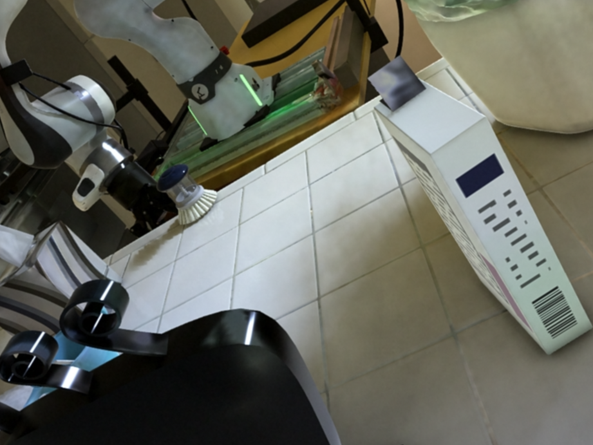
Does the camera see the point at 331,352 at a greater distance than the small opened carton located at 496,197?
Yes
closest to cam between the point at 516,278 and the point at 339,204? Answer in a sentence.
Weighing the point at 516,278 against the point at 339,204 for camera distance, the nearer is the point at 516,278.
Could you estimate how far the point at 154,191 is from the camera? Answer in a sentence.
Seen from the camera, the point at 154,191 lies at a depth of 98.6 cm.
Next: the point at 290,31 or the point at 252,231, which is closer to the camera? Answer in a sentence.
In the depth comparison of the point at 290,31 and the point at 252,231, the closer one is the point at 252,231.
